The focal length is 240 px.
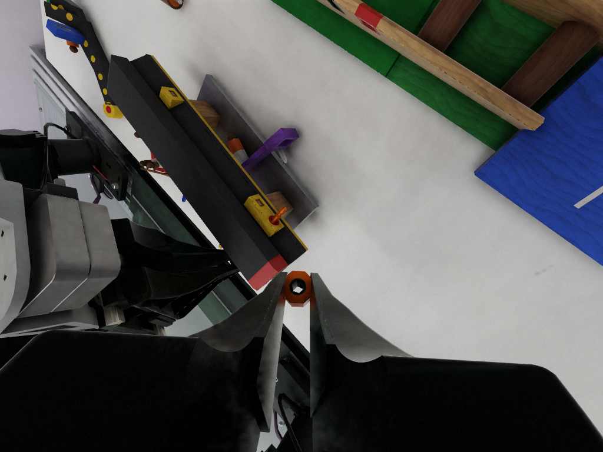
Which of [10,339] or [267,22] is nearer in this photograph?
[10,339]

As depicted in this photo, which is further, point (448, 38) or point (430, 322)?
point (430, 322)

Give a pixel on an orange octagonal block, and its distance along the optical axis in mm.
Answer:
[302,278], 131 mm

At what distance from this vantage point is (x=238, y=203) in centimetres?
21.5

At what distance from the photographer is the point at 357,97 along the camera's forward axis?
209mm

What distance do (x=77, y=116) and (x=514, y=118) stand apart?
66.8 cm

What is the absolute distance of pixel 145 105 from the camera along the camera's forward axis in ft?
0.73

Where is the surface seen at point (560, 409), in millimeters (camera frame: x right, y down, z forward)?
(25, 18, 24)

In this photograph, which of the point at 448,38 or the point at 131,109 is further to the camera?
the point at 131,109

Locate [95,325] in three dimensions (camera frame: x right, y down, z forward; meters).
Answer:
(-0.115, 0.055, 0.135)

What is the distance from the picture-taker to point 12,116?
588 millimetres

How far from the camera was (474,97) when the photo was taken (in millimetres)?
155

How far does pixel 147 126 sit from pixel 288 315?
279 mm

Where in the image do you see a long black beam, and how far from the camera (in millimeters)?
[205, 192], 214 millimeters

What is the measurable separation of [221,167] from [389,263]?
187 millimetres

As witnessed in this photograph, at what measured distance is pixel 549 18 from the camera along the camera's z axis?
13.5cm

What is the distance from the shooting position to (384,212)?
22.6 centimetres

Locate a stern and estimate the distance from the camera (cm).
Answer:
[69,9], 36.0 cm

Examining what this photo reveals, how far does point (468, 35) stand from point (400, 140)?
7.4 cm

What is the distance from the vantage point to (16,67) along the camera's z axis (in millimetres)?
537
